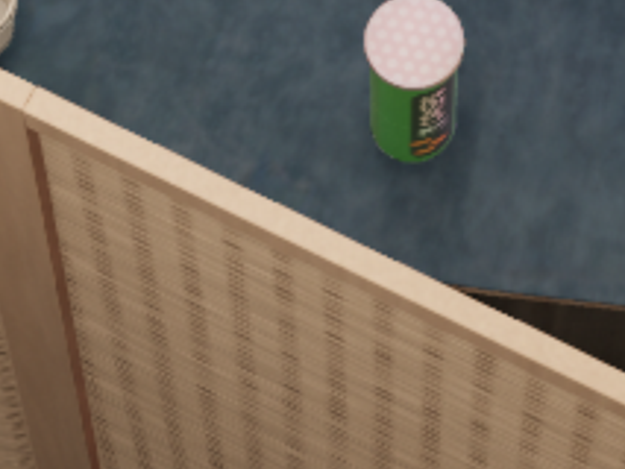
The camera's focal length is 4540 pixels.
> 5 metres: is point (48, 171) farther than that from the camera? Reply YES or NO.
NO
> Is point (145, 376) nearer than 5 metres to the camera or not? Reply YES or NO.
YES
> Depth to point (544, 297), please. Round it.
3.7 metres
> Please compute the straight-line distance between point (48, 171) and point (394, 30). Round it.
0.7 metres
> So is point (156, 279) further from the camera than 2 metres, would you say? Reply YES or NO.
YES
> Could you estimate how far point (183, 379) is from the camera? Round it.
3.2 metres
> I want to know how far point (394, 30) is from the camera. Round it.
3.6 metres
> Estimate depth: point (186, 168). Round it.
2.7 metres
